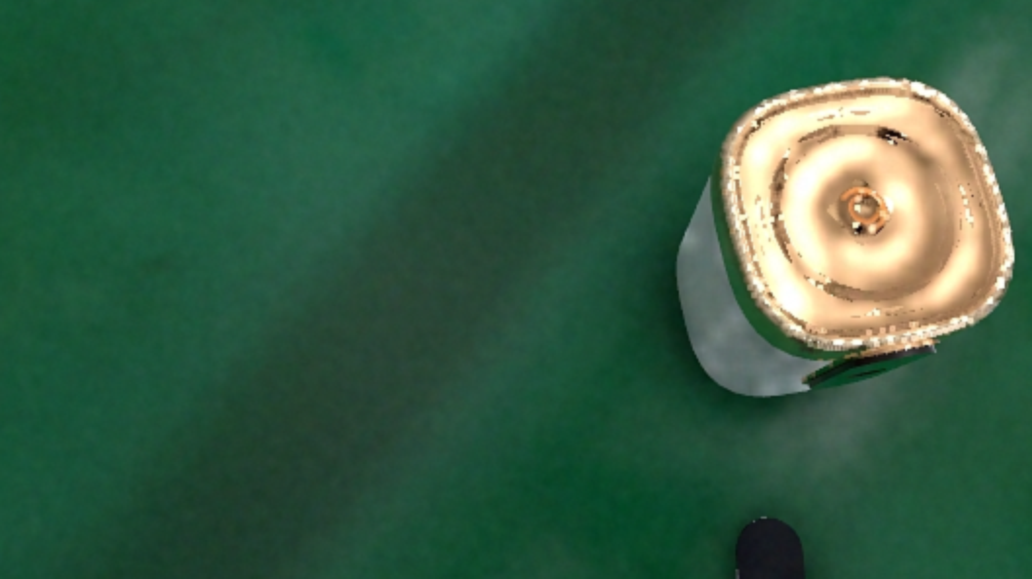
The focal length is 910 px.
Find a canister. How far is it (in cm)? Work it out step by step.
Position in the image: (843, 248)
Endpoints: (806, 88), (870, 377)
Apparent span = √((870 - 806)² + (377 - 88)²) = 296 px
Real span ≈ 5.4 cm
Distance = focal length · real span / apparent span = 910 · 5.4 / 296 = 16.6 cm
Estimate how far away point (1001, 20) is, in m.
0.26
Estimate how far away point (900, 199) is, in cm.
16.4
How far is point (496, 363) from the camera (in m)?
0.23
